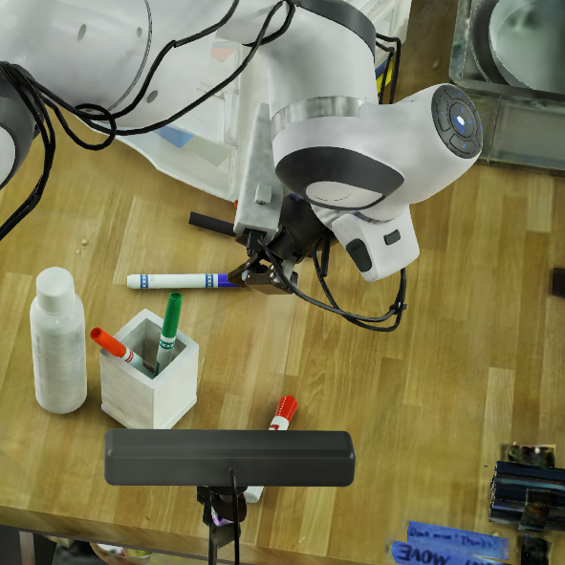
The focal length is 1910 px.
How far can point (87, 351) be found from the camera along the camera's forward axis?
1905 mm

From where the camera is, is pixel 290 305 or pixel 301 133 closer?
pixel 301 133

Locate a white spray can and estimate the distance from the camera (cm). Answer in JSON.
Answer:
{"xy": [50, 356], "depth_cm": 177.9}

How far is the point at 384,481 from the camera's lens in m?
1.83

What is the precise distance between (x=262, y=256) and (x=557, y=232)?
35.7cm

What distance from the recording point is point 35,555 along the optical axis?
8.582 feet

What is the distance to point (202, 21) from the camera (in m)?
1.52

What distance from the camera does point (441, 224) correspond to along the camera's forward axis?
203.2cm

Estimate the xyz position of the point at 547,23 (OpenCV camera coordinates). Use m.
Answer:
(0.306, -0.299, 2.209)

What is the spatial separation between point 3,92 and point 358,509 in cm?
63.4

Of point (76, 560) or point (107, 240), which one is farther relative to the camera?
point (76, 560)

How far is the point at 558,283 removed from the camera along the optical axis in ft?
6.54

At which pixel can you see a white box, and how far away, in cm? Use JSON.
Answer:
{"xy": [139, 390], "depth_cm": 178.5}

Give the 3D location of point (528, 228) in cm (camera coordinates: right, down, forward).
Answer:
(26.1, -5.8, 203.6)

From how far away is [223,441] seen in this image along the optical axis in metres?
1.34

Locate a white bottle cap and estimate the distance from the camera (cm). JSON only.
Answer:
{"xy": [59, 288], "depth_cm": 172.2}

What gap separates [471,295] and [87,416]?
41.9cm

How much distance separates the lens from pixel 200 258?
1985 millimetres

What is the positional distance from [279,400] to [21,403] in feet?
0.83

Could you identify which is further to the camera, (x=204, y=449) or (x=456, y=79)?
(x=456, y=79)
